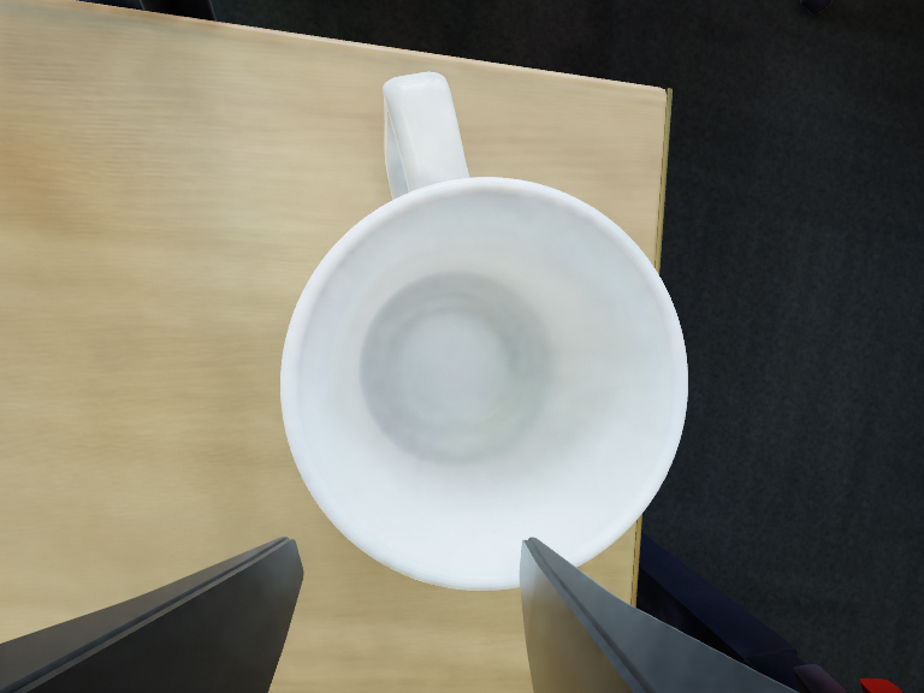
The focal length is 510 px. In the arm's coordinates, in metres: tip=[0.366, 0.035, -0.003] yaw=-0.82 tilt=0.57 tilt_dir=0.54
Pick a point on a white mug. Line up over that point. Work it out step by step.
White mug: pixel (466, 371)
Going straight down, the gripper lands at: (403, 466)
Gap right in the image ≈ 0.025 m
Gap up in the image ≈ 0.030 m
Image right, in the arm's axes = (cos(yaw), sin(yaw)) = (cos(-0.82), sin(-0.82)) = (0.682, -0.731)
Image up, in the arm's axes = (-sin(yaw), cos(yaw)) = (0.731, 0.682)
Move = gap right × image right + gap up × image up = 0.025 × (0.682, -0.731) + 0.030 × (0.731, 0.682) = (0.039, 0.002) m
New position = tip + move = (0.366, 0.035) + (0.039, 0.002) = (0.405, 0.037) m
Distance to move = √(0.039² + 0.002²) = 0.039 m
Lined up to begin with (within 0.02 m)? 0.039 ≥ 0.02, so no
